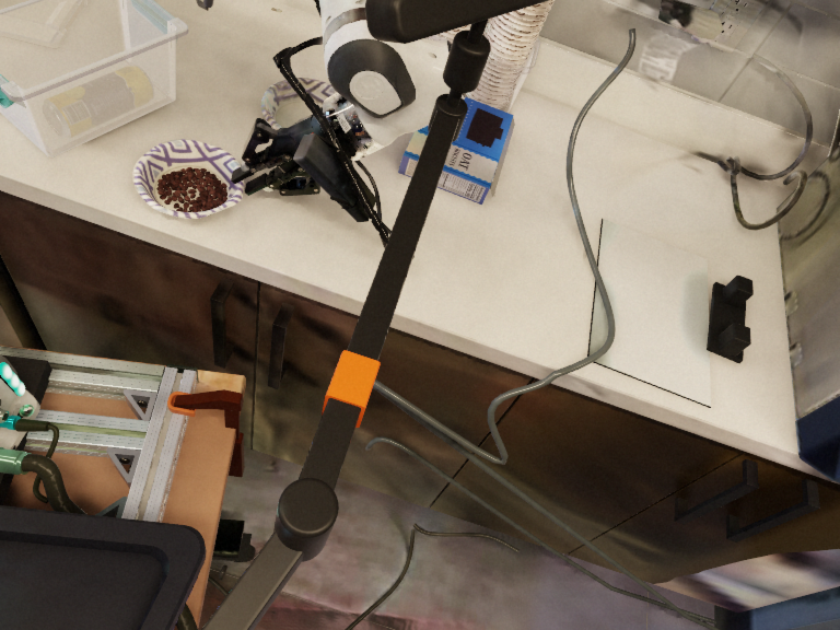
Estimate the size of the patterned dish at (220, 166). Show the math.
Physical size ≈ 15.0 cm
Edge pixels: (132, 172), (243, 186)
Size in the image = √((243 - 132)² + (186 - 172)²) = 112 px
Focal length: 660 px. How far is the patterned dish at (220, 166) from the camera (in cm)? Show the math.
Distance = focal length × physical size / size in the image = 660 × 15.0 / 112 = 88.4 cm
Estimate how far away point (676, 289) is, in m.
1.073
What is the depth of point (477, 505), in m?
1.482
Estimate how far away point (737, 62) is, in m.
1.137
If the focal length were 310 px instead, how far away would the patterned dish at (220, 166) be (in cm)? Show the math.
Distance = focal length × physical size / size in the image = 310 × 15.0 / 112 = 41.5 cm
